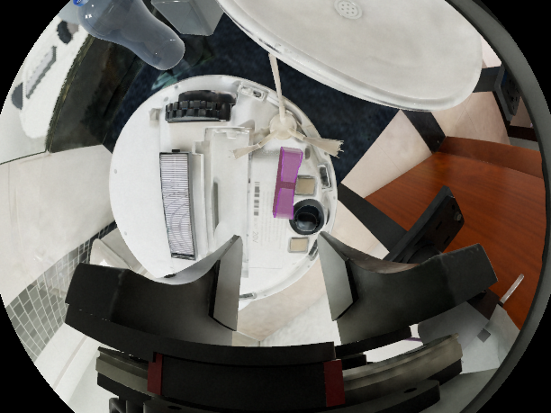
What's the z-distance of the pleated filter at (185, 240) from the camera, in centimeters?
24.9cm.
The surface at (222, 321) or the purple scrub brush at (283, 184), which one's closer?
The surface at (222, 321).
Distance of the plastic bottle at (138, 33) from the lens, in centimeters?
12.5cm.
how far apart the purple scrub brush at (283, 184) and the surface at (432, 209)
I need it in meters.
0.204m.
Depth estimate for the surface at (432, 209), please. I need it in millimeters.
210mm.
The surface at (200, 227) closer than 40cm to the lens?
Yes.
